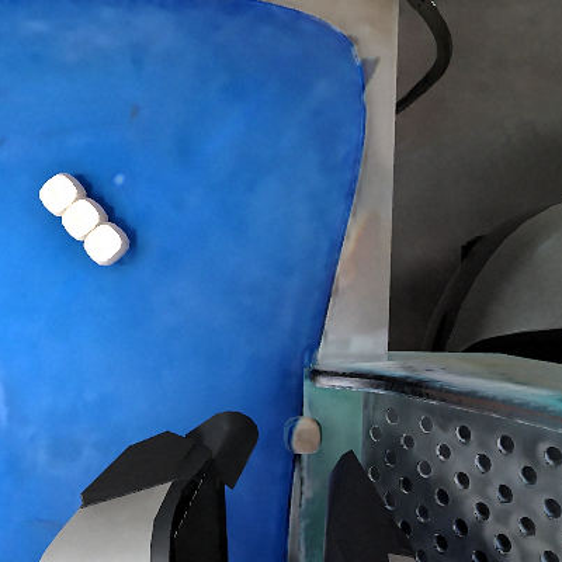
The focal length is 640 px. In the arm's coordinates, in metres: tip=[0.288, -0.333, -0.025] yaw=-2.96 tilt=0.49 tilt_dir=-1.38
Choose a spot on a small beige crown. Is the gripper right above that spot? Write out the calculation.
Small beige crown: pixel (297, 434)
Where the gripper would land: (285, 446)
Gap right in the picture ≈ 0.003 m
Gap up in the picture ≈ 0.005 m
Picture right, in the arm's axes = (cos(yaw), sin(yaw)) = (cos(-2.96), sin(-2.96)) = (-0.984, -0.181)
Picture up, in the arm's axes = (-sin(yaw), cos(yaw)) = (0.181, -0.984)
Move = gap right * picture right + gap up * picture up = 0.003 * (-0.984, -0.181) + 0.005 * (0.181, -0.984) = (-0.002, -0.005) m
New position = tip + move = (0.288, -0.333) + (-0.002, -0.005) = (0.286, -0.338) m
Length of the move = sqrt((-0.002)^2 + (-0.005)^2) = 0.005 m
Lined up (within 0.02 m)? 0.005 < 0.02, so yes
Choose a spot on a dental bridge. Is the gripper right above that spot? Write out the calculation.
Dental bridge: pixel (77, 224)
Where the gripper would land: (285, 446)
Gap right in the picture ≈ -0.051 m
Gap up in the picture ≈ 0.057 m
Picture right, in the arm's axes = (cos(yaw), sin(yaw)) = (cos(-2.96), sin(-2.96)) = (-0.984, -0.181)
Picture up, in the arm's axes = (-sin(yaw), cos(yaw)) = (0.181, -0.984)
Move = gap right * picture right + gap up * picture up = -0.051 * (-0.984, -0.181) + 0.057 * (0.181, -0.984) = (0.061, -0.047) m
New position = tip + move = (0.288, -0.333) + (0.061, -0.047) = (0.349, -0.380) m
Length of the move = sqrt(0.061^2 + (-0.047)^2) = 0.077 m
Lined up (within 0.02 m)? 0.077 >= 0.02, so no
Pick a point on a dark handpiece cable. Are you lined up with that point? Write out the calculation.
Dark handpiece cable: pixel (423, 9)
Where the gripper would land: (285, 446)
Gap right in the picture ≈ 0.036 m
Gap up in the picture ≈ 0.112 m
Picture right, in the arm's axes = (cos(yaw), sin(yaw)) = (cos(-2.96), sin(-2.96)) = (-0.984, -0.181)
Picture up, in the arm's axes = (-sin(yaw), cos(yaw)) = (0.181, -0.984)
Move = gap right * picture right + gap up * picture up = 0.036 * (-0.984, -0.181) + 0.112 * (0.181, -0.984) = (-0.015, -0.117) m
New position = tip + move = (0.288, -0.333) + (-0.015, -0.117) = (0.273, -0.450) m
Length of the move = sqrt((-0.015)^2 + (-0.117)^2) = 0.118 m
Lined up (within 0.02 m)? 0.118 >= 0.02, so no
